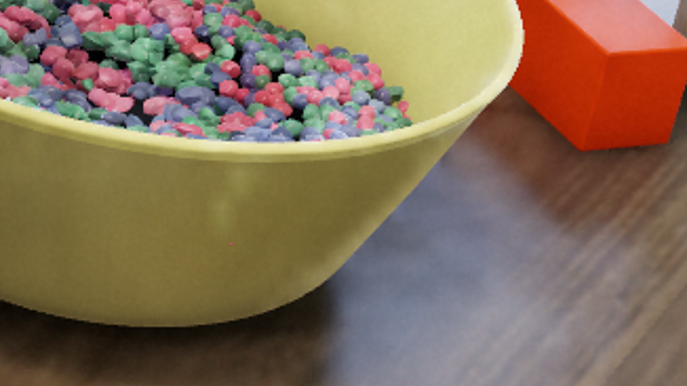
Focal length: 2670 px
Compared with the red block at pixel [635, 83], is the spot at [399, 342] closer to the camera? Yes.
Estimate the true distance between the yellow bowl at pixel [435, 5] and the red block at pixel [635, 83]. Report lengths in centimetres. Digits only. 8.4
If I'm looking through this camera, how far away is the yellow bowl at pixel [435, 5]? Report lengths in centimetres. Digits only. 64.4
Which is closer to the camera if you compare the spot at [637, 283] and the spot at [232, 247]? spot at [232, 247]
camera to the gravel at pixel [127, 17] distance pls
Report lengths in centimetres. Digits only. 66.2
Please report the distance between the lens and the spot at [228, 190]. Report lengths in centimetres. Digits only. 54.2
